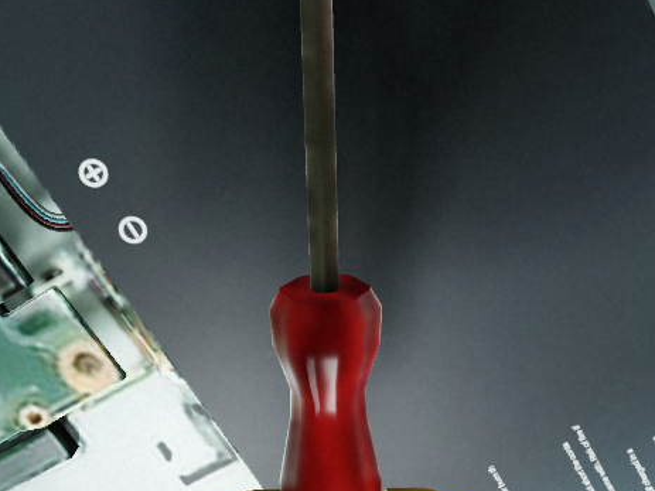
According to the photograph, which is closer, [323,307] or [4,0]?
[323,307]

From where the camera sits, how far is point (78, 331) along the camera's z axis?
0.12 metres

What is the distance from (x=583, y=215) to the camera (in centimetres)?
11.5

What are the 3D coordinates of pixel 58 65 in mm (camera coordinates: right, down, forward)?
(-37, -25, 110)

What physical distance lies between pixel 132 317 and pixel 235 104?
1.67 inches

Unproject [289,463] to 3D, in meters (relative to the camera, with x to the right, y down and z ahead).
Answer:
(-0.004, 0.023, 0.083)

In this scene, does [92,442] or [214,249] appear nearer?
[214,249]

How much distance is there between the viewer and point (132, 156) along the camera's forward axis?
11.4cm

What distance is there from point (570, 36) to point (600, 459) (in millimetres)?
67

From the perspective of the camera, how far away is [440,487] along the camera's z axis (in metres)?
0.13

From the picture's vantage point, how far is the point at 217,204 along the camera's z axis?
4.56 inches

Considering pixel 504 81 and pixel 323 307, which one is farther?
pixel 504 81

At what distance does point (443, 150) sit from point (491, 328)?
2.9 centimetres

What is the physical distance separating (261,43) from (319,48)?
0.131 ft

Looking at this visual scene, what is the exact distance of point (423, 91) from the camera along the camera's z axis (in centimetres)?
11.0

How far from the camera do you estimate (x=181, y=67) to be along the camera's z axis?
0.360ft

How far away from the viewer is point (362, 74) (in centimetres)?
10.9

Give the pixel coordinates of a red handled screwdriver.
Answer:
(333, 406)
